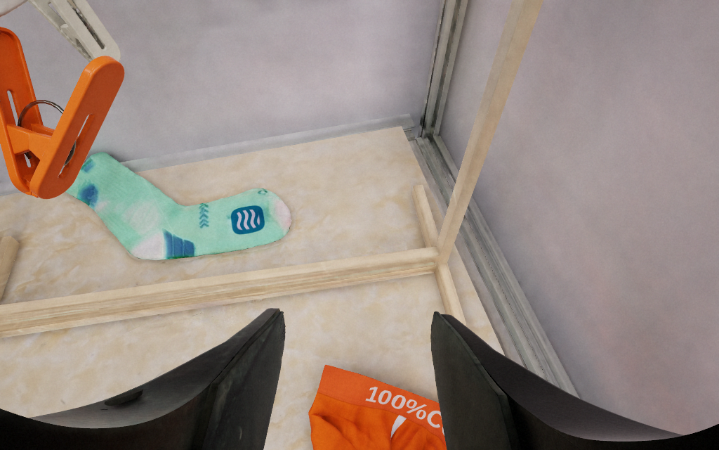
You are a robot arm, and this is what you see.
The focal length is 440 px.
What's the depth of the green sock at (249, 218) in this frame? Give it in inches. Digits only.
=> 26
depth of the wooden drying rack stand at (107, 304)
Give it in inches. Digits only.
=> 21
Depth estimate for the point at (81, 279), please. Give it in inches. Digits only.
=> 24
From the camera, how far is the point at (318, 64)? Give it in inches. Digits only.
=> 27
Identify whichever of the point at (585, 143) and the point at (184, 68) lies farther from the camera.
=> point at (184, 68)
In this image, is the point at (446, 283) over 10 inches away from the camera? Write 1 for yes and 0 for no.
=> 1
